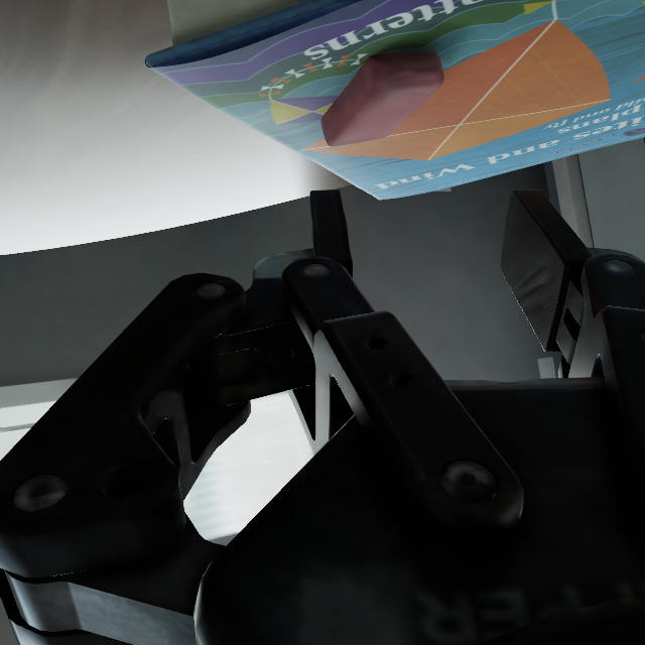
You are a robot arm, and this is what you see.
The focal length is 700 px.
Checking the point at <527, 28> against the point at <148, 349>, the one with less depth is the point at <148, 349>.
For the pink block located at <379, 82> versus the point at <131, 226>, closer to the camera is the pink block located at <379, 82>.
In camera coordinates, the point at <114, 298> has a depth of 198.1 cm.
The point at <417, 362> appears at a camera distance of 9.2 cm.
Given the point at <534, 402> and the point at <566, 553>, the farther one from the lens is the point at <534, 402>.
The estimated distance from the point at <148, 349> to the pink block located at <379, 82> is 10.8 cm.
